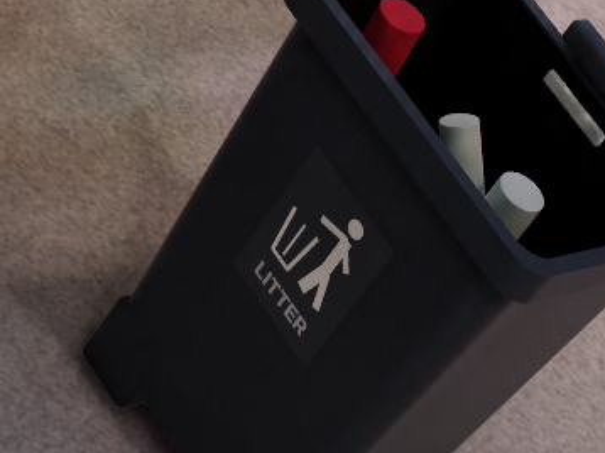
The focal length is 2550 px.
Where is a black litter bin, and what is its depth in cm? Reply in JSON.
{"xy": [367, 185], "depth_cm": 144.5}
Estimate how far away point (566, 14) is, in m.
2.332
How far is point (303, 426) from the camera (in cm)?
149.9
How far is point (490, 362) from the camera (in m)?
1.486
